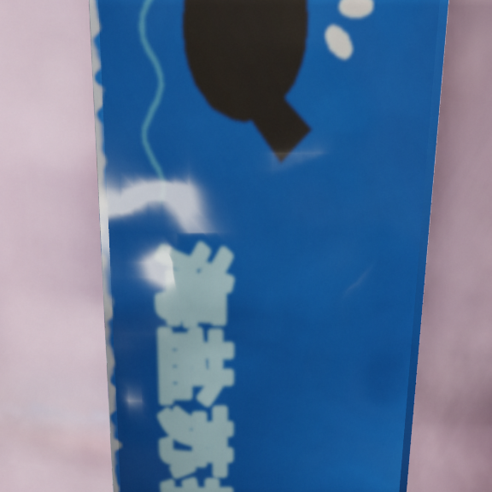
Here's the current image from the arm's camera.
(1) Sideways move to line up with point (x=482, y=39), please. (in mm)
Solution: right by 48
(2) Would the gripper have to move left or right to meet point (x=478, y=452)?
Solution: right
(3) Advance the TCP 120 mm along its approach direction: would it remain short of point (x=482, y=39)?
Solution: No.
